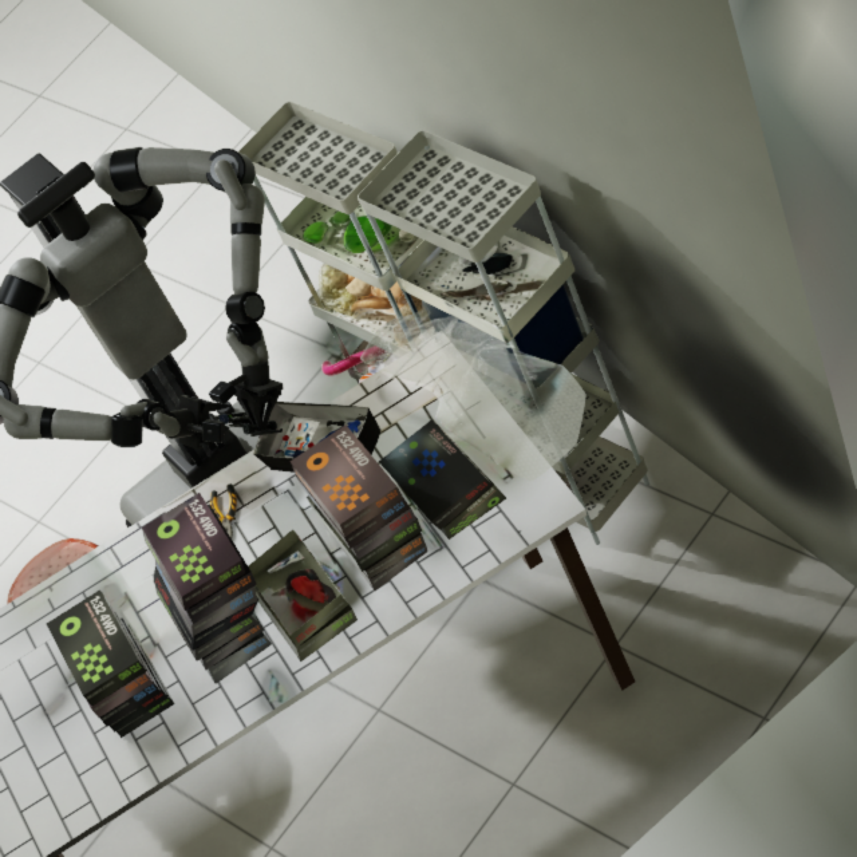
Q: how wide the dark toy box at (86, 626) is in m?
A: 0.13
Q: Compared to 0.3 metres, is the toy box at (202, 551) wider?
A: No.
